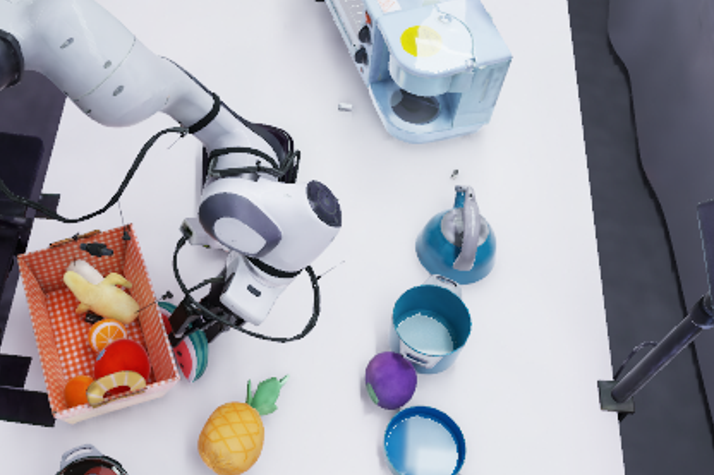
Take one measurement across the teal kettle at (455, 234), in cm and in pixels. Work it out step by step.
True size: about 12.0 cm
Endpoints: (432, 216), (493, 265)
Apparent size = sqrt((493 - 432)^2 + (265 - 216)^2) = 78 px
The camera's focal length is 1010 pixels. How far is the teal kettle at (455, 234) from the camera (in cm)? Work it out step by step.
Depth = focal length * true size / apparent size = 1010 * 12.0 / 78 = 155.4 cm
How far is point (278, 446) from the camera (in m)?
1.428
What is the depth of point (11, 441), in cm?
143.5
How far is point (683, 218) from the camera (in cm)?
237.6
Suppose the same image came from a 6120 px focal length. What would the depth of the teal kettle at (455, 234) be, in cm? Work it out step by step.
Depth = focal length * true size / apparent size = 6120 * 12.0 / 78 = 941.5 cm
